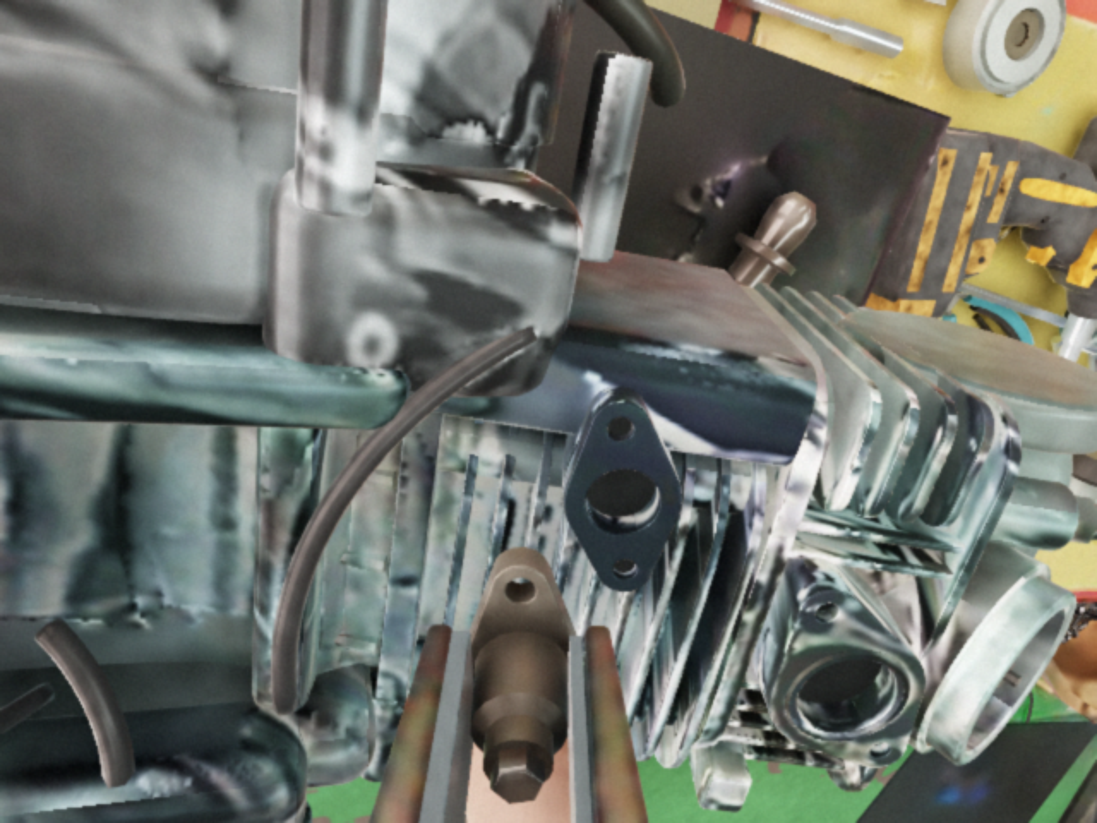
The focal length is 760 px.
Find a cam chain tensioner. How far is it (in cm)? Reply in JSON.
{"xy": [511, 626], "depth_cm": 13.1}
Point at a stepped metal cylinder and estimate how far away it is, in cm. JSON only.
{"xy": [770, 234], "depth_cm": 35.0}
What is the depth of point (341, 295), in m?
0.135
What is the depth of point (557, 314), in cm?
15.0
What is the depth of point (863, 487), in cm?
17.5
